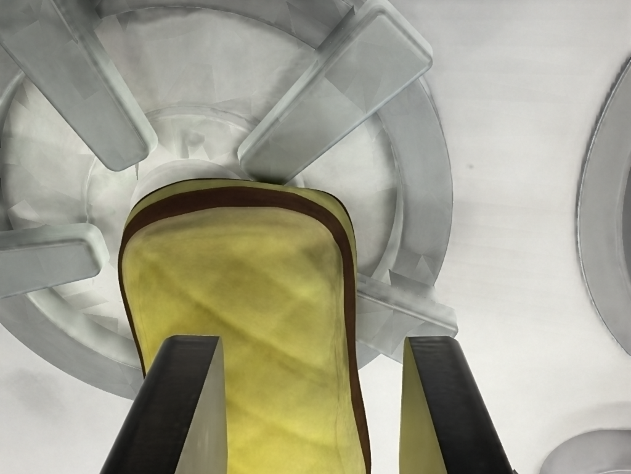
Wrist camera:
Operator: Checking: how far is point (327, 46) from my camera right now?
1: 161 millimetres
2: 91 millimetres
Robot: 1
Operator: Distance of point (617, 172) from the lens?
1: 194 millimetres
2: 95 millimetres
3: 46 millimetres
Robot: 1
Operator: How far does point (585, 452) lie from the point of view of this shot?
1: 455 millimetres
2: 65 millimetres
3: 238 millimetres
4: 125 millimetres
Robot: 3
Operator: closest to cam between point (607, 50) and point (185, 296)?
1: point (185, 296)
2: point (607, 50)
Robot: 1
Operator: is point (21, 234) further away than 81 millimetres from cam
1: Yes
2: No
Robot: 1
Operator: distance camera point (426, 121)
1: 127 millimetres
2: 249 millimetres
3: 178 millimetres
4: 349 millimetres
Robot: 3
